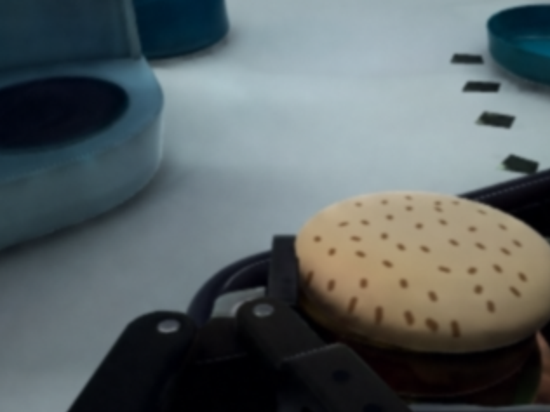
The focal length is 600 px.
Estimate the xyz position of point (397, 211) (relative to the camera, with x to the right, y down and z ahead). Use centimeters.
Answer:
(3.3, 0.1, 16.2)

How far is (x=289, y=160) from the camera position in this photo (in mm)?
338

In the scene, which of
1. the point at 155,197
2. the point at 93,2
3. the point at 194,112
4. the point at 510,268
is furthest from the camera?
the point at 194,112

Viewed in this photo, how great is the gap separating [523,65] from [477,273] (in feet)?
1.003

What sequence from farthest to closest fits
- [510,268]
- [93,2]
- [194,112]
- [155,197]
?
[194,112] > [93,2] > [155,197] > [510,268]

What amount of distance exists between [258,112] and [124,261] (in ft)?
0.501

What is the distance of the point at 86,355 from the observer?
231mm

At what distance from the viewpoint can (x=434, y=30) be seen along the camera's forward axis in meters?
0.495

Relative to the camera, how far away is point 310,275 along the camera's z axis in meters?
0.143

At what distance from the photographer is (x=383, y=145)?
0.347 metres

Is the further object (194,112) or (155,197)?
(194,112)

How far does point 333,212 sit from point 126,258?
0.140 metres

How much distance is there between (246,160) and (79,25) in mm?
125

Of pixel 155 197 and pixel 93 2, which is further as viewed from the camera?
pixel 93 2

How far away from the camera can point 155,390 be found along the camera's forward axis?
99mm

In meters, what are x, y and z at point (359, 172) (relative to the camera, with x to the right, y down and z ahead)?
(0.046, -0.018, 0.325)

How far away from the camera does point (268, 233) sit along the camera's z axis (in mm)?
286

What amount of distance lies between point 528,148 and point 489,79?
0.095 metres

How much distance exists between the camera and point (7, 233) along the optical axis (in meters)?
0.276

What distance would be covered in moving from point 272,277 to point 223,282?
7.7 cm

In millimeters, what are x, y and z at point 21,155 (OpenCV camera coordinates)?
(-114, -23, 274)

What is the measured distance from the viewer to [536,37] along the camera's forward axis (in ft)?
1.527
